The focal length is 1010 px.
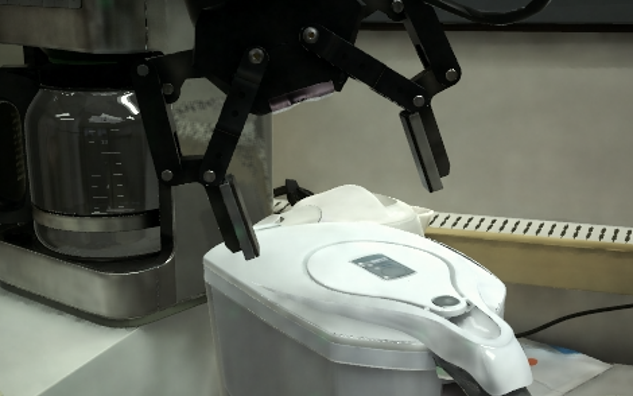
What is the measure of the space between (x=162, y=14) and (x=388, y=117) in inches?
15.35

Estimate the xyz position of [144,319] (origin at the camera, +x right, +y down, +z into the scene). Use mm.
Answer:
(-143, 102, 841)

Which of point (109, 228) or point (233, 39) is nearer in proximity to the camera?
point (233, 39)

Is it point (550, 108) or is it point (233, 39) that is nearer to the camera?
point (233, 39)

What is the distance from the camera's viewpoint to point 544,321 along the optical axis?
1125 millimetres

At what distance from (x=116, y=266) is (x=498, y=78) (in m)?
0.46

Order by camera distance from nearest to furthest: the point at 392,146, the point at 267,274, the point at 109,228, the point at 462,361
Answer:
the point at 462,361
the point at 267,274
the point at 109,228
the point at 392,146

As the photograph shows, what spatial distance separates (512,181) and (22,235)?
515 millimetres

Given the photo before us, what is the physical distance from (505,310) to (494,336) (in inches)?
25.44

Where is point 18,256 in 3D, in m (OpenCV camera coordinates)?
(-0.267, 0.052, 0.904)

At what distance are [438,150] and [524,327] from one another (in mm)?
705

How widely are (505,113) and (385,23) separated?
161mm

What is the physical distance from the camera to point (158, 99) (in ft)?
1.50

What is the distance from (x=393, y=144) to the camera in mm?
1139

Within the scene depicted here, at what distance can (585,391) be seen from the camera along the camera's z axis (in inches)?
39.75

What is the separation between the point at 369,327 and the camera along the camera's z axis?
1.684 feet

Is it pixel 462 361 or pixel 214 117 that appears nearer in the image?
pixel 462 361

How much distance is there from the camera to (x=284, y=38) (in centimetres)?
45.8

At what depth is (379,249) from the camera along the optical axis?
59.1 centimetres

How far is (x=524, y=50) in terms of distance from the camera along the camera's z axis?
105.8 centimetres

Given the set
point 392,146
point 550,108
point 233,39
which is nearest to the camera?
point 233,39

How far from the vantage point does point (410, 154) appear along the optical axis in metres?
1.14

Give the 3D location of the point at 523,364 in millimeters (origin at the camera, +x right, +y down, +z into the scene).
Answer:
(102, 82, 496)
